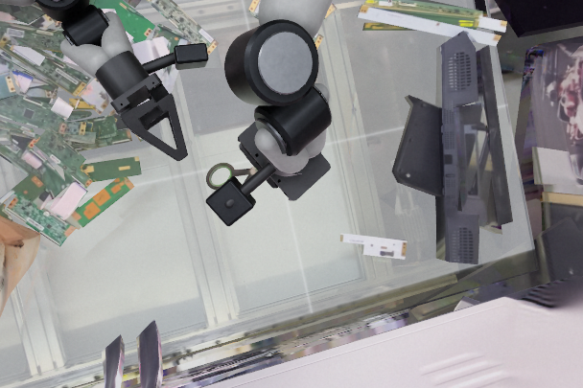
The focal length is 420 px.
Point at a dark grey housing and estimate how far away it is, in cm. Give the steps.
Position in the image: (473, 175)
Opposite edges: (436, 74), (461, 263)
Size in the image = √((461 − 436)² + (263 − 74)²) = 191 px
Real size ≈ 40.3 cm
Depth = focal length × real size / size in the image = 420 × 40.3 / 191 = 88.6 cm
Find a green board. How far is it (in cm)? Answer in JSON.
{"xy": [202, 36], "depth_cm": 80.5}
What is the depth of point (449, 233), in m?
0.858
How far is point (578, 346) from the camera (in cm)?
45.4
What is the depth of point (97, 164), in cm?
77.3
